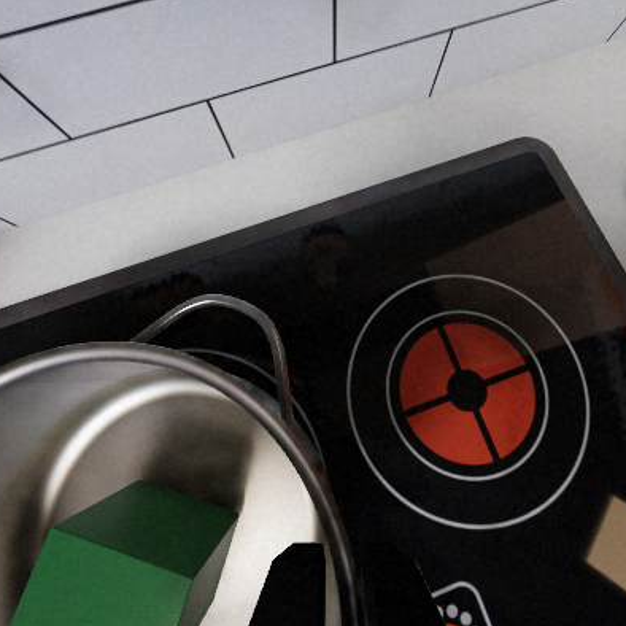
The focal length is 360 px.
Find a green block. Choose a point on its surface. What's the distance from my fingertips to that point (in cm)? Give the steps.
Where the fingertips would meet: pixel (342, 573), depth: about 8.6 cm
Green block: pixel (154, 561), depth: about 8.4 cm
Forward = object depth - fingertip depth = 8.4 - 8.6 = -0.2 cm
Right of the fingertips: about -4.4 cm
Down from the fingertips: about -0.5 cm
Straight-line distance = sqrt(forward^2 + right^2 + down^2) = sqrt((-0.2)^2 + (-4.4)^2 + (-0.5)^2) = 4.4 cm
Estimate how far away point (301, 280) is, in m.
0.145
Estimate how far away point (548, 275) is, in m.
0.145
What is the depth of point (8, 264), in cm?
15.1
